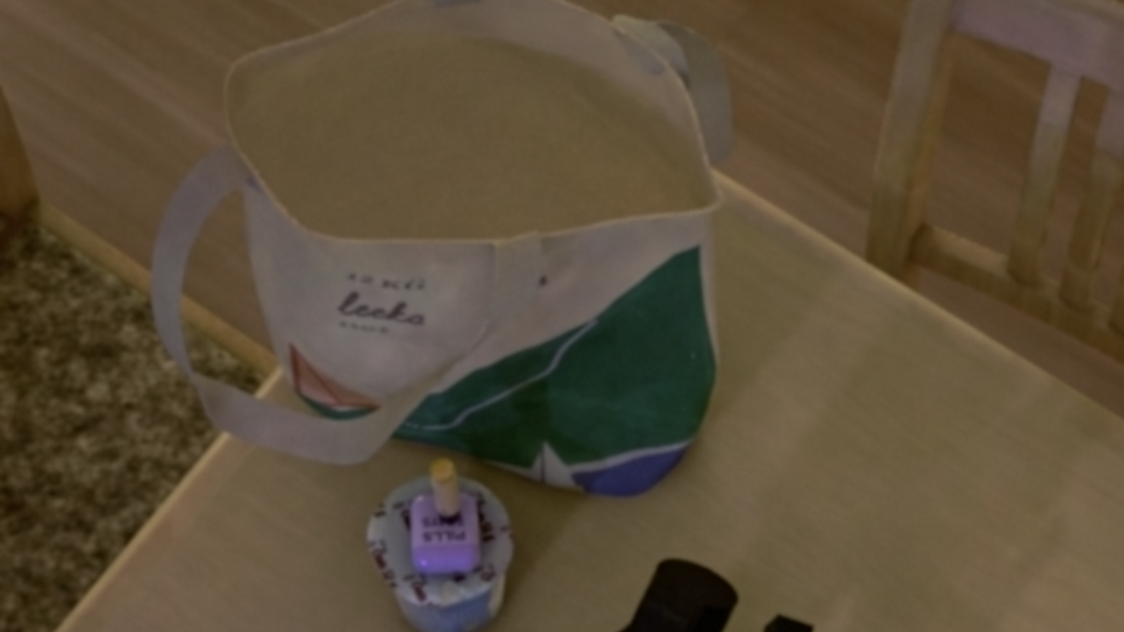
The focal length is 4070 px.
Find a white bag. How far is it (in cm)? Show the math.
Pixel: (537, 322)
Endpoints: (183, 178), (713, 241)
Apparent size = sqrt((713 - 183)^2 + (241 - 178)^2) = 534 px
Actual size: about 34.7 cm
Depth = focal length * actual size / apparent size = 4070 * 34.7 / 534 = 264.5 cm
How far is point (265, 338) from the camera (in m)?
3.747
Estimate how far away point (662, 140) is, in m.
2.683
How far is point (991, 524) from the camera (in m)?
2.842
